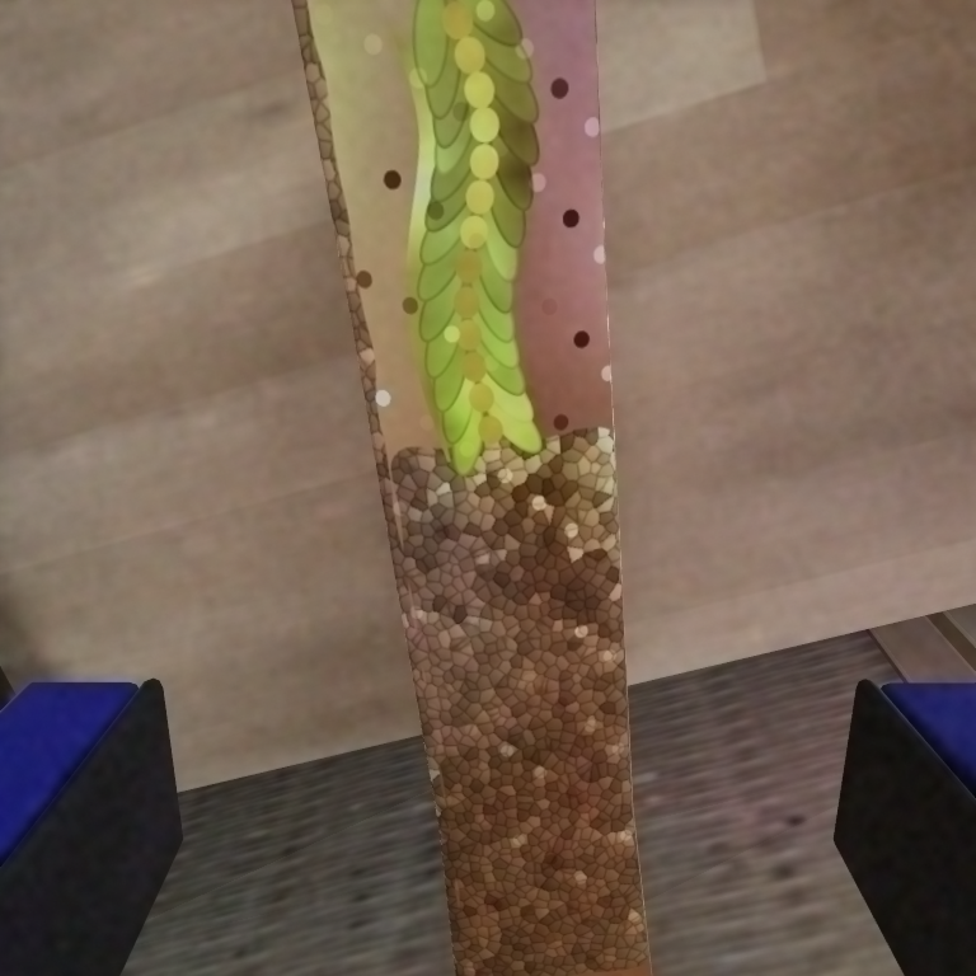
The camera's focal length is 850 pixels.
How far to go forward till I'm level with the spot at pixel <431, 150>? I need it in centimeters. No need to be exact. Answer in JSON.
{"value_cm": 4}
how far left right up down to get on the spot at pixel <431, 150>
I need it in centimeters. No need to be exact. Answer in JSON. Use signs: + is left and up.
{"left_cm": 1, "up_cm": 6}
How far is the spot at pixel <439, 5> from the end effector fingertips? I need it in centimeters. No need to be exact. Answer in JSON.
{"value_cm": 8}
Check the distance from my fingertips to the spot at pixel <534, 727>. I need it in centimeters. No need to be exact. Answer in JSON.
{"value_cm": 5}
